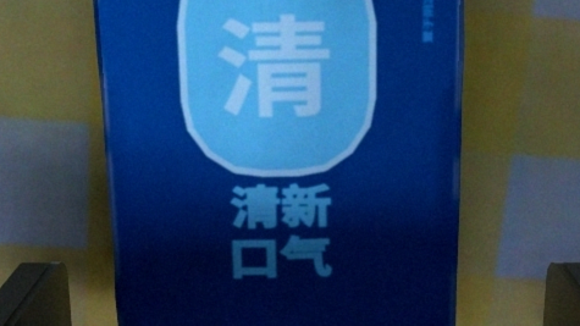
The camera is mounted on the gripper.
The surface at (73,180) lies ahead of the gripper tips, along the gripper axis, by 1.6 cm.
The hand-frame displacement from the fingertips to the surface at (25,239) is 5.8 cm to the left, 0.5 cm up and 1.5 cm forward.
The lateral and vertical move bringing the gripper in line with the surface at (73,180) is 4.7 cm to the left and 1.8 cm up.
